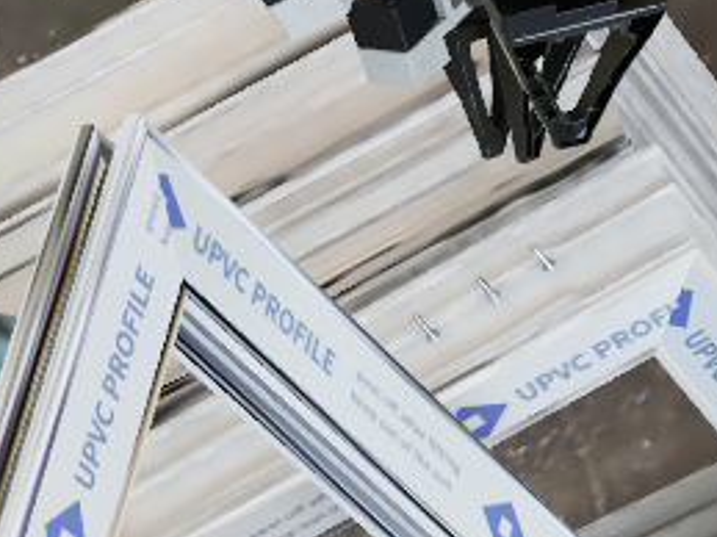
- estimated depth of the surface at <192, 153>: 2.1 m
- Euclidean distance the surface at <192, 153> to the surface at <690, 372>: 0.3 m
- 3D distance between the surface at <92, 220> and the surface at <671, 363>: 0.4 m
